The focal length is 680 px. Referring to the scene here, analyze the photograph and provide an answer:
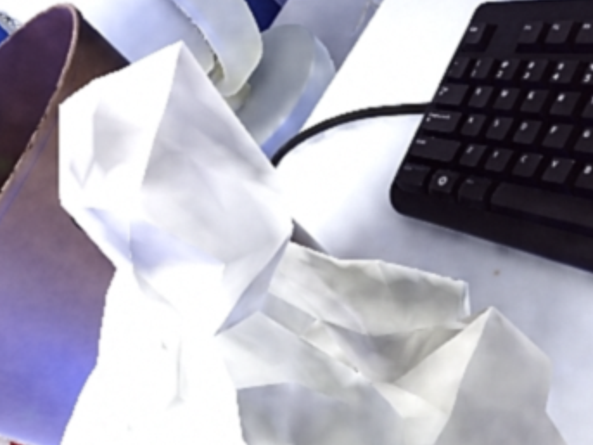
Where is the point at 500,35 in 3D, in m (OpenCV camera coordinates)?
(0.129, -0.119, 0.451)

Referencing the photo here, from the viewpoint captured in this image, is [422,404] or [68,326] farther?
[68,326]

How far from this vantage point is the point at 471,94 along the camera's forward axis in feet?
1.463

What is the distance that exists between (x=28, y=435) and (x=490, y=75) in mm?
337

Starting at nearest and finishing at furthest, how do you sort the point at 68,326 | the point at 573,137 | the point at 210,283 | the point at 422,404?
1. the point at 210,283
2. the point at 422,404
3. the point at 68,326
4. the point at 573,137

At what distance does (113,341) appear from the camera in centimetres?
9.6

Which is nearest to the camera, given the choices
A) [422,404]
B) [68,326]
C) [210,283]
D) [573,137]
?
[210,283]

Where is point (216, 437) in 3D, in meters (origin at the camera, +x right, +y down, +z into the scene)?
(-0.007, 0.019, 0.060)

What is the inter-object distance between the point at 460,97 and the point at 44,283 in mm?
301

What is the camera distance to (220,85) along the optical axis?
69.2 centimetres

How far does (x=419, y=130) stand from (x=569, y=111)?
106 mm

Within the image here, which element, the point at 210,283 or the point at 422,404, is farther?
the point at 422,404

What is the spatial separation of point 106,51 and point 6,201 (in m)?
0.091

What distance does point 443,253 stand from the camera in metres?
0.430

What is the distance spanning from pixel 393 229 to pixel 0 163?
258mm

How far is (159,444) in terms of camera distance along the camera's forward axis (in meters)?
0.060

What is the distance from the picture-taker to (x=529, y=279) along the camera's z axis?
15.10 inches

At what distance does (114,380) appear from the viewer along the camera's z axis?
76 millimetres

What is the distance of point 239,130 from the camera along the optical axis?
6.8 centimetres

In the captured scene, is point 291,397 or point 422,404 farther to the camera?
point 422,404

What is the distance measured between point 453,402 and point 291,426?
0.026 metres

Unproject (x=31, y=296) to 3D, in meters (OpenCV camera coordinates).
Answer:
(-0.097, 0.027, 0.239)

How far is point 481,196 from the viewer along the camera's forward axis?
0.404m
